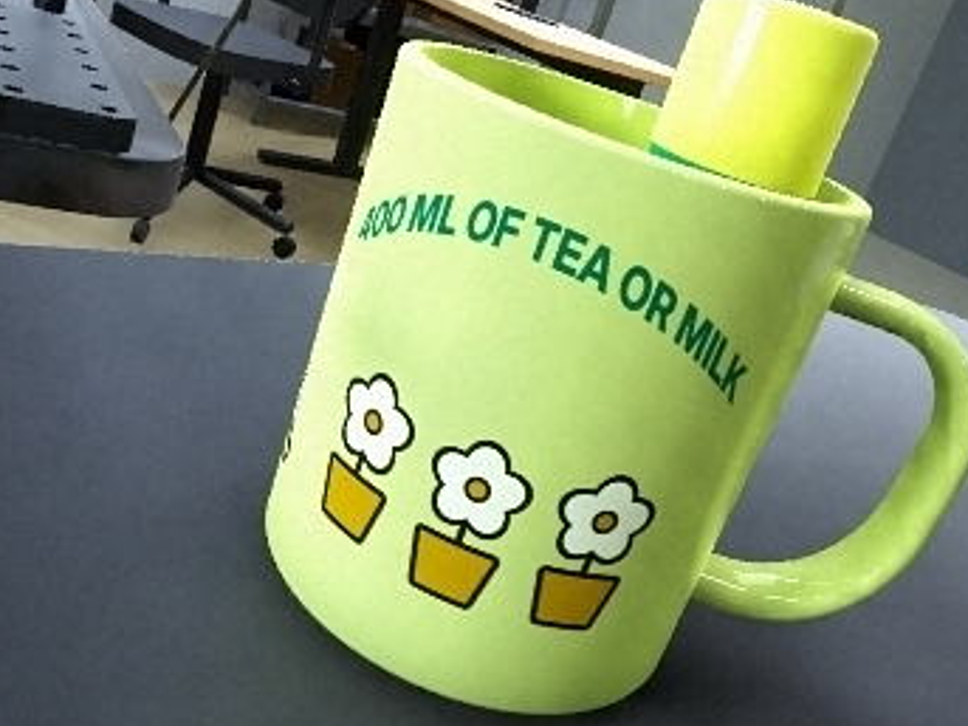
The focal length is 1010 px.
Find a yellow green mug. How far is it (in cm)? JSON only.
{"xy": [455, 492], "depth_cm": 15.6}
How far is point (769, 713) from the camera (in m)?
0.191
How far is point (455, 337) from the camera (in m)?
0.152
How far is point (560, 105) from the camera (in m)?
0.216
